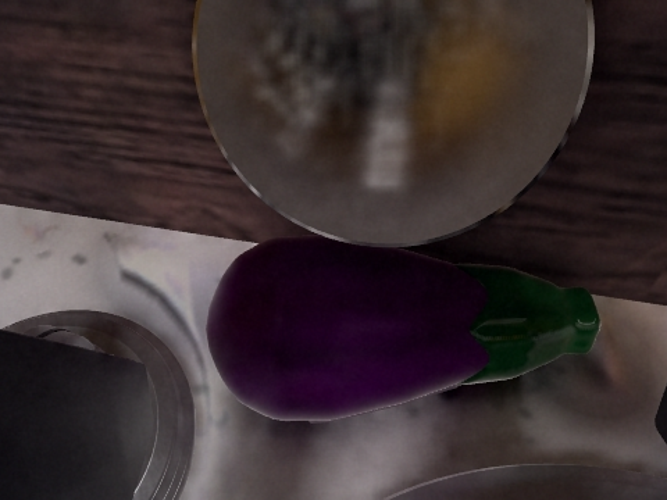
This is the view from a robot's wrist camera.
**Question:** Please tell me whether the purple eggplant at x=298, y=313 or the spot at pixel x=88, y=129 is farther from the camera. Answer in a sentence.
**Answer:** Between the spot at pixel x=88, y=129 and the purple eggplant at x=298, y=313, the one that lies farther from the camera is the spot at pixel x=88, y=129.

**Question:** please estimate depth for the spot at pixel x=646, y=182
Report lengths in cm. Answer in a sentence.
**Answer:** From the lens, the spot at pixel x=646, y=182 is about 10.6 cm away.

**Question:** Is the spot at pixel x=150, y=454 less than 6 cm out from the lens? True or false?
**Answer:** False

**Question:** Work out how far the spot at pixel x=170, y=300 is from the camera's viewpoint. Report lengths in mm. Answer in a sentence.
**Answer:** The depth of the spot at pixel x=170, y=300 is 135 mm.

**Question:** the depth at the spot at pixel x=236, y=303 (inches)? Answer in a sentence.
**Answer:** The spot at pixel x=236, y=303 sits 4.0 in from the camera.

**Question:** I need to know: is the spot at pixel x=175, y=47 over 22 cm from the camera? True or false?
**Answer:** False

